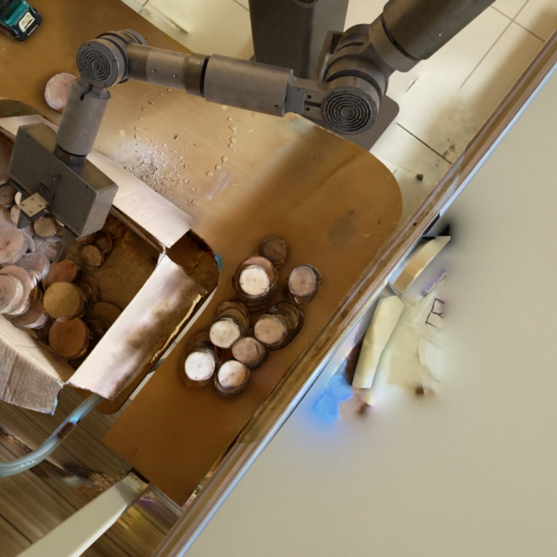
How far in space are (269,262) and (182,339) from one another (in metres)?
0.20

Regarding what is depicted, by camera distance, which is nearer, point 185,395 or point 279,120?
point 185,395

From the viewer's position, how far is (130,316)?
81.1cm

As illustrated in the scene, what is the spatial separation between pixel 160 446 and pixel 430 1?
713 mm

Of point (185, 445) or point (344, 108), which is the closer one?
point (344, 108)

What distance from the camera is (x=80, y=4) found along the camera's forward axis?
37.86 inches

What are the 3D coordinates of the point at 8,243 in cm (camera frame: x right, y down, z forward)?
(-46.3, -5.9, 92.5)

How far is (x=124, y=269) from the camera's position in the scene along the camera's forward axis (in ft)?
3.13

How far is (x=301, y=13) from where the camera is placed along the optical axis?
99.7 centimetres

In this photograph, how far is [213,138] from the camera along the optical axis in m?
0.92

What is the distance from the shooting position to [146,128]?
3.035 ft

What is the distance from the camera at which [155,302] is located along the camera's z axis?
0.84 metres

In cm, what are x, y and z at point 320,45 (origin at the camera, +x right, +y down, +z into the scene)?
(8.9, -49.8, 115.4)

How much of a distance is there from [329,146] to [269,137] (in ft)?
0.34

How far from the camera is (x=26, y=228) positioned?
0.97m

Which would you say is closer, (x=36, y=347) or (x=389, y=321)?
(x=389, y=321)

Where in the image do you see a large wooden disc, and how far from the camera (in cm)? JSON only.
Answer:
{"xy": [68, 339], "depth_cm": 86.6}

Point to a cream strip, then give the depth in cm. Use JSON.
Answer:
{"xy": [369, 359], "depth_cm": 71.9}

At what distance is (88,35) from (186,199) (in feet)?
1.15
